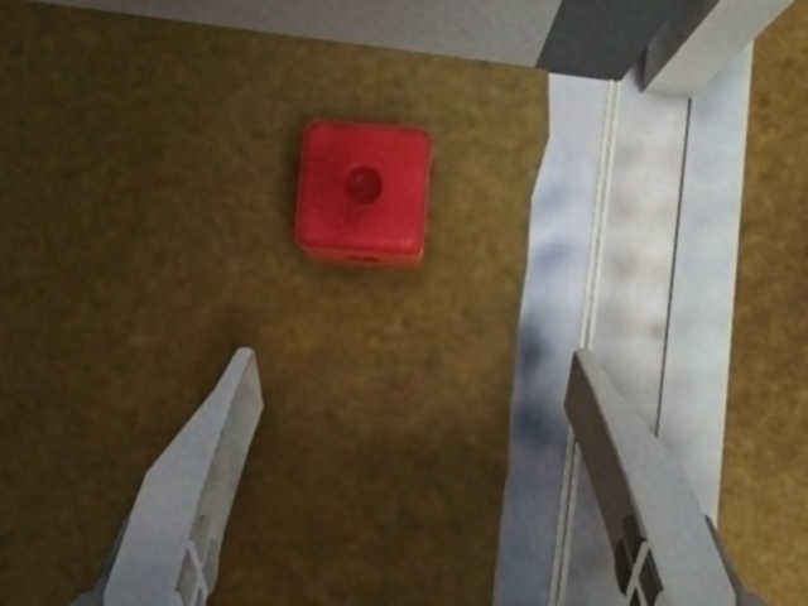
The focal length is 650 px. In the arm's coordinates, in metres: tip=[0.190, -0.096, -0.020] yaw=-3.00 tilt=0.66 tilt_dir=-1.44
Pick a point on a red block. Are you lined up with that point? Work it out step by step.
Red block: pixel (375, 202)
Going straight down, the gripper lands at: (411, 371)
Gap right in the image ≈ -0.010 m
Gap up in the image ≈ 0.044 m
Image right, in the arm's axes = (cos(yaw), sin(yaw)) = (cos(-3.00), sin(-3.00)) = (-0.990, -0.141)
Image up, in the arm's axes = (-sin(yaw), cos(yaw)) = (0.141, -0.990)
Move = gap right * image right + gap up * image up = -0.010 * (-0.990, -0.141) + 0.044 * (0.141, -0.990) = (0.016, -0.042) m
New position = tip + move = (0.190, -0.096) + (0.016, -0.042) = (0.206, -0.138) m
Length of the move = sqrt(0.016^2 + (-0.042)^2) = 0.045 m
Lined up (within 0.02 m)? 0.045 >= 0.02, so no
